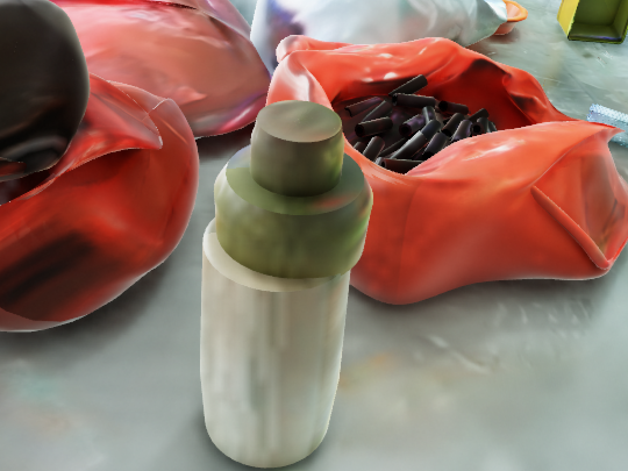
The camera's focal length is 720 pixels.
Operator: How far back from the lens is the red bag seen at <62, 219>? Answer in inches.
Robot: The red bag seen at <62, 219> sits about 16.0 in away.
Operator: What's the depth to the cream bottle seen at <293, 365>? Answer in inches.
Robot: Looks like 13.4 in.
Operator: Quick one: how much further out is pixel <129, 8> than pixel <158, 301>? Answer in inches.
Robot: 6.8 in more distance.
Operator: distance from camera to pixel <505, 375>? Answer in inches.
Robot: It's roughly 18.1 in from the lens.
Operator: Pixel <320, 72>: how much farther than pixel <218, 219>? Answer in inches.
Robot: Just about 8.7 in.
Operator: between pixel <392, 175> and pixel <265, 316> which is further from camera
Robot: Farther: pixel <392, 175>
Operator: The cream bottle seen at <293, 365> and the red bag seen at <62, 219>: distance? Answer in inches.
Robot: Estimated: 6.5 in.
